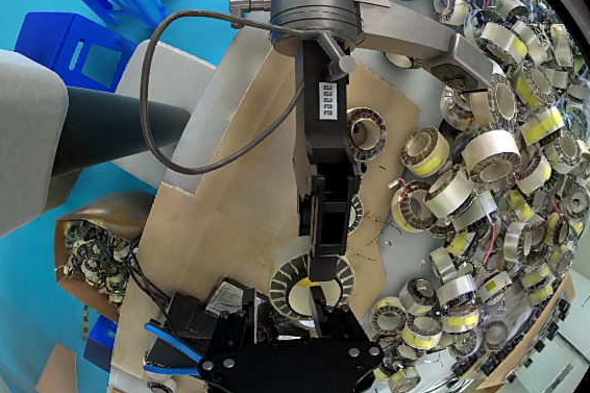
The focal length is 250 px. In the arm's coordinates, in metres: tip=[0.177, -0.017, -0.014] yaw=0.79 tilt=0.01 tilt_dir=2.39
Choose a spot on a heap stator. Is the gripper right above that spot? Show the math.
Heap stator: pixel (460, 0)
Spot straight below the gripper: (282, 292)
Gap right in the picture ≈ 0.269 m
Gap up in the picture ≈ 0.318 m
Picture right, in the arm's axes = (cos(yaw), sin(yaw)) = (cos(0.79), sin(0.79)) = (0.704, 0.710)
Picture up, in the arm's axes = (-sin(yaw), cos(yaw)) = (-0.710, 0.704)
Move = gap right × picture right + gap up × picture up = 0.269 × (0.704, 0.710) + 0.318 × (-0.710, 0.704) = (-0.036, 0.415) m
New position = tip + move = (0.177, -0.017) + (-0.036, 0.415) = (0.141, 0.398) m
Distance to move = √((-0.036)² + 0.415²) = 0.417 m
Lined up (within 0.02 m)? 0.417 ≥ 0.02, so no
